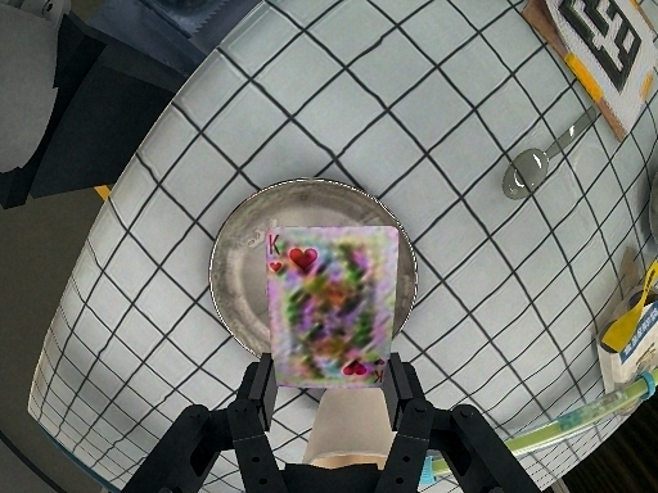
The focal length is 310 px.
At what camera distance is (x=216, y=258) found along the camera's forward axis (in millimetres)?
194

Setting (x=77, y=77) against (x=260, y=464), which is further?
(x=77, y=77)

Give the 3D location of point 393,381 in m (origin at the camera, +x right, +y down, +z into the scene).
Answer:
(0.029, 0.060, 0.127)

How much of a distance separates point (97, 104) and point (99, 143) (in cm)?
5.6

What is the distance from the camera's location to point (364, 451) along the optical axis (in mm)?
149

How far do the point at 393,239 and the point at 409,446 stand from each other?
80 millimetres

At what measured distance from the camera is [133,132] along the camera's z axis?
11.18 inches

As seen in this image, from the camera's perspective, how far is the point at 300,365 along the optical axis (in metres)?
0.144

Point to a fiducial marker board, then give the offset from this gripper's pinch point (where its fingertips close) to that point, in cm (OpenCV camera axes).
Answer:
[609, 39], offset (24.9, -24.9, -0.3)

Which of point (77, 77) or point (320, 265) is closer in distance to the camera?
point (320, 265)

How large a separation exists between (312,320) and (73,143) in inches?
10.43

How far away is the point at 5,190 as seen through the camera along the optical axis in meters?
0.163

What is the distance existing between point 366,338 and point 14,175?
0.987ft

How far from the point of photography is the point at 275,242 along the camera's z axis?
0.417ft

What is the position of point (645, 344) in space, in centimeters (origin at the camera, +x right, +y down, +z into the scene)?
(32.6, 10.1, 18.8)

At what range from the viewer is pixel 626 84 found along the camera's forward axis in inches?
6.27

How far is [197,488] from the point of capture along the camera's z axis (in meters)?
0.087

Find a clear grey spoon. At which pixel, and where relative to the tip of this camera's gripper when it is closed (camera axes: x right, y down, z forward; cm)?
(531, 176), offset (14.6, -11.5, 3.6)

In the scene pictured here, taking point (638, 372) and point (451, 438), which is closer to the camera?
point (451, 438)

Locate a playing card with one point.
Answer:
(311,339)
